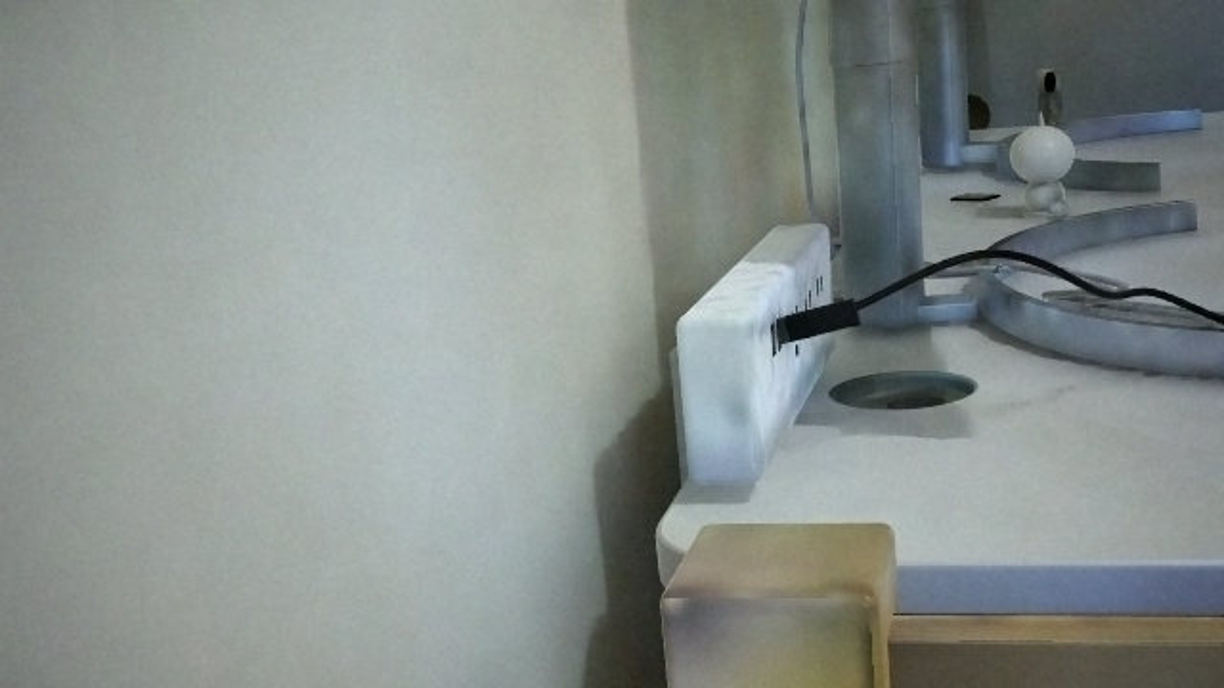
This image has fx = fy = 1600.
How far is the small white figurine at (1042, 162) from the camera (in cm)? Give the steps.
Real size ~ 7.6 cm
Edge pixels: (1042, 113), (1042, 217)
Size in pixels = 217 - 113 = 104 px
Distance = focal length * real size / size in pixels = 1600 * 7.6 / 104 = 116.9 cm
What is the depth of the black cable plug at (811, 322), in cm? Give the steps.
Real size ~ 3.2 cm
Edge pixels: (778, 331), (856, 311)
Size in pixels = sqrt((856 - 778)**2 + (331 - 311)**2) = 81 px
Distance = focal length * real size / size in pixels = 1600 * 3.2 / 81 = 63.2 cm
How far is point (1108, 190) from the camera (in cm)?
125.9
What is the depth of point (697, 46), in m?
0.85
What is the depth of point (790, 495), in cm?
60.9
